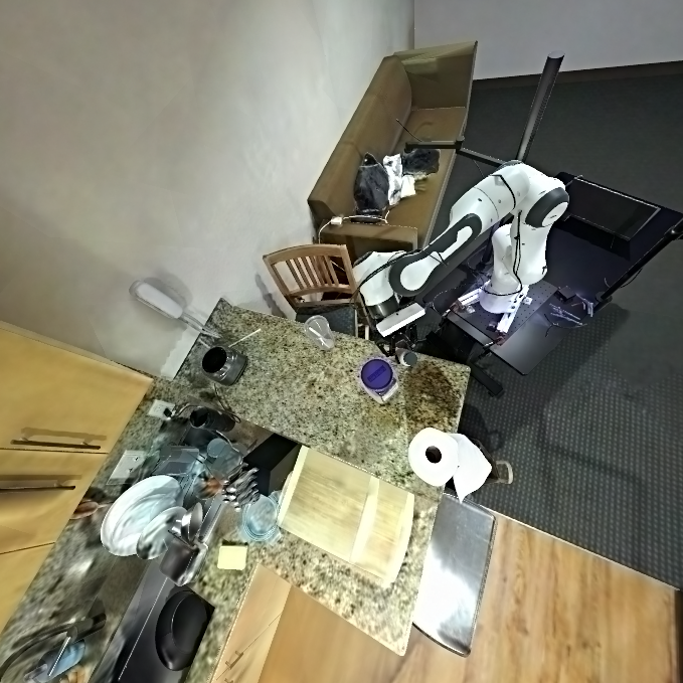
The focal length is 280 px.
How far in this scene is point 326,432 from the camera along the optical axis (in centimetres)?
114.0

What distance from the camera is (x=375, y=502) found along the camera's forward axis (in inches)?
42.75

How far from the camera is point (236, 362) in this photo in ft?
4.228

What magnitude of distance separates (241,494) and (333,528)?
0.370m

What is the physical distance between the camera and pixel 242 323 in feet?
4.776

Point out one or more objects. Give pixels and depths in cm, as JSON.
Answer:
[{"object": "transparent container", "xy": [325, 334], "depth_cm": 111.4}, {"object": "knife block", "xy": [260, 475], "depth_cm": 105.1}, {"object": "wooden chair", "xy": [347, 317], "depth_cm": 171.3}]

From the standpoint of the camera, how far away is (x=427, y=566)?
1.153m

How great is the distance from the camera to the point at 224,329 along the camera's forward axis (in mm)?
1468

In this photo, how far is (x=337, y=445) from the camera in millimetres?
1110

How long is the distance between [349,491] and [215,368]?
761 millimetres

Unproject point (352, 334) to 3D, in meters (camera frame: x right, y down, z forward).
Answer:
(0.058, -0.044, 1.684)

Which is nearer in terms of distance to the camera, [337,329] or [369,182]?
[337,329]

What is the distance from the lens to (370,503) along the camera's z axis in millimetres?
1088

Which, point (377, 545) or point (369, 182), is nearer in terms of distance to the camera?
point (377, 545)

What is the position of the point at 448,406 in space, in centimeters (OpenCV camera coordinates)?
(39.2, 24.2, 107.2)

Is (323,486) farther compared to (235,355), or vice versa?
(235,355)

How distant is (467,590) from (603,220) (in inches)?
68.95

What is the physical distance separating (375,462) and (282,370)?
1.825 feet
